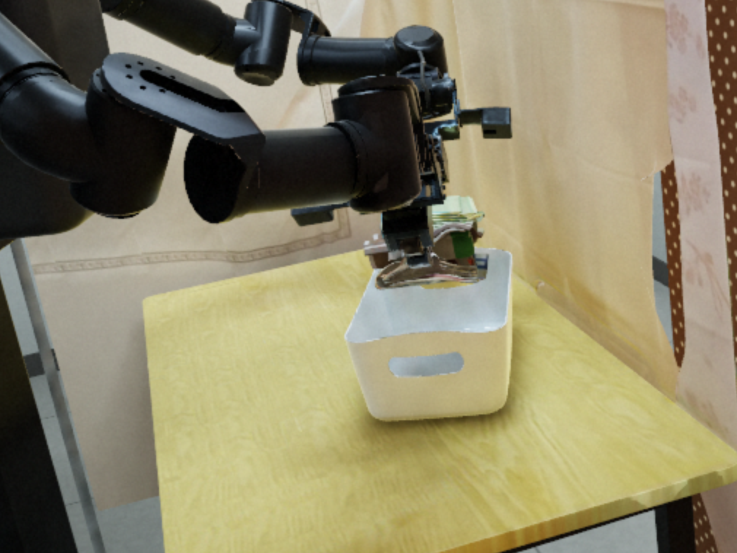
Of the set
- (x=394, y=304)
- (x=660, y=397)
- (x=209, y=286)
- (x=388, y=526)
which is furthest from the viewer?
(x=209, y=286)

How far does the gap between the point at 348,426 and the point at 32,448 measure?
18.56 inches

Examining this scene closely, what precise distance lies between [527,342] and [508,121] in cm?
31.1

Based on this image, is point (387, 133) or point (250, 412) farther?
point (250, 412)

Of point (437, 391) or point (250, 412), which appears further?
point (250, 412)

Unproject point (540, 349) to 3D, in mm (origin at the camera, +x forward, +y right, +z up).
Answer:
(1392, 237, -101)

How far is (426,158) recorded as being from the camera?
1.071 metres

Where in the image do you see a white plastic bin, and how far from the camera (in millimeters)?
[415, 369], 1390 millimeters

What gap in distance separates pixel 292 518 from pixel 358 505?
71mm

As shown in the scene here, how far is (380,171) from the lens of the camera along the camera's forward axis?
0.963m

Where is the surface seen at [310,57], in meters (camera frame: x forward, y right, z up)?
(1.567, -0.091, 0.340)

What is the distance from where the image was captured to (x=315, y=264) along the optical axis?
1.900m

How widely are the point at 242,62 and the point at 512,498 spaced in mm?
816

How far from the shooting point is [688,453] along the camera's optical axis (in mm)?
1086

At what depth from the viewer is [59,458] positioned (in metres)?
2.987

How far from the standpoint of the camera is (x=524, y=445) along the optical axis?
115.8 cm

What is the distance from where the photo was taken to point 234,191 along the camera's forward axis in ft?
2.826

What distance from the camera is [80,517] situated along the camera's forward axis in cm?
265.7
